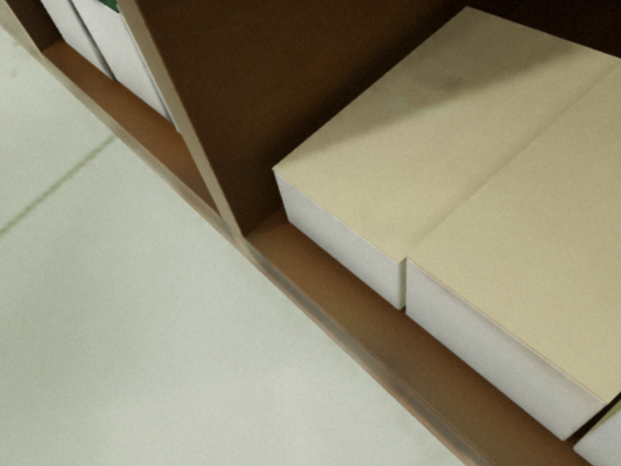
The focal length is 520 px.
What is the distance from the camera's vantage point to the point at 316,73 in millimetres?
194

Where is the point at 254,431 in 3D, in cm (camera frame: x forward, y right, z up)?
(20.6, -2.5, -8.0)

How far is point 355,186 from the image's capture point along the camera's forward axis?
184 mm

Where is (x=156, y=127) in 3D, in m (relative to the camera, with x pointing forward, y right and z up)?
(0.268, -0.085, 0.057)

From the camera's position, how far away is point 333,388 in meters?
0.21

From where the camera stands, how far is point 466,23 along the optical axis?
0.22 meters

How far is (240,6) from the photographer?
152 mm

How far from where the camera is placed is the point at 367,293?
0.20 m

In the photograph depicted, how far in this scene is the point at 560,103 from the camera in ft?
0.63

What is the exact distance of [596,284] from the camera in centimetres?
15.0

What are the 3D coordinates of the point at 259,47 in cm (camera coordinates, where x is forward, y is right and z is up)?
(16.6, -1.9, 5.8)

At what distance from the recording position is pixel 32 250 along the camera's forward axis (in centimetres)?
27.1
